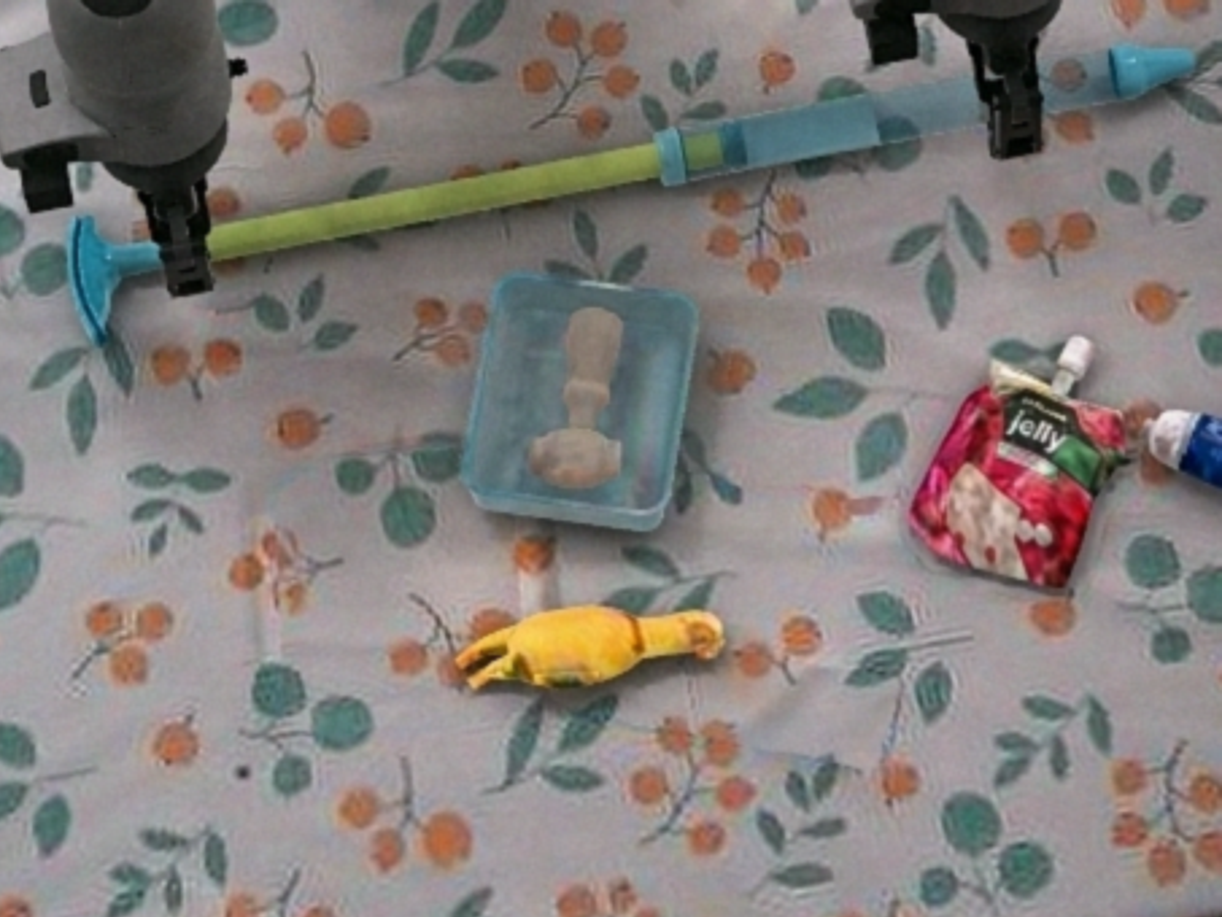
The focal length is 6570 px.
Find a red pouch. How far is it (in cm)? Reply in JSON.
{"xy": [1018, 473], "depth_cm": 363.1}
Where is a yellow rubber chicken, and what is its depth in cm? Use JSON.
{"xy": [554, 637], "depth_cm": 359.7}
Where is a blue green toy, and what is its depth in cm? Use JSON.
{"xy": [770, 128], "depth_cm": 371.4}
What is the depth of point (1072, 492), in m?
3.63
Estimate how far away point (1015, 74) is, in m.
3.60
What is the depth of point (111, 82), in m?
3.45
